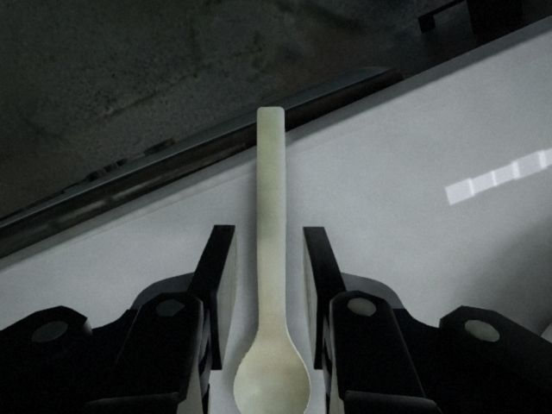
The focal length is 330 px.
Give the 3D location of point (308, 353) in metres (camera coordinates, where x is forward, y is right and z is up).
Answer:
(0.156, 0.015, -0.070)

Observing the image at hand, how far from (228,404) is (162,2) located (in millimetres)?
1001

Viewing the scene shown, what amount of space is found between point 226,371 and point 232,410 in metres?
0.027

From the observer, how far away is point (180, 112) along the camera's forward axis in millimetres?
970

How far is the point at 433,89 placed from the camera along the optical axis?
0.380 feet

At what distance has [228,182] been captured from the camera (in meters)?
0.128

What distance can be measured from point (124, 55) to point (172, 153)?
0.920m

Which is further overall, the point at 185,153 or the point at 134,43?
the point at 134,43

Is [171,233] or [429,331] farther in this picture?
[171,233]

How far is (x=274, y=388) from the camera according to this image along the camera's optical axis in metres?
0.158

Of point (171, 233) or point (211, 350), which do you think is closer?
point (211, 350)

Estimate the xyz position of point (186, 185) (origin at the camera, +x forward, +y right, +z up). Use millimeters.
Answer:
(138, -38, 9)

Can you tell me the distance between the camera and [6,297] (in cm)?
14.6

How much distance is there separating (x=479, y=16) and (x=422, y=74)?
11.3cm

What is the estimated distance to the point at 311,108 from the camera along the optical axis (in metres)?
0.157

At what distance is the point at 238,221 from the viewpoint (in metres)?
0.133

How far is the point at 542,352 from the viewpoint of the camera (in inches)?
2.00
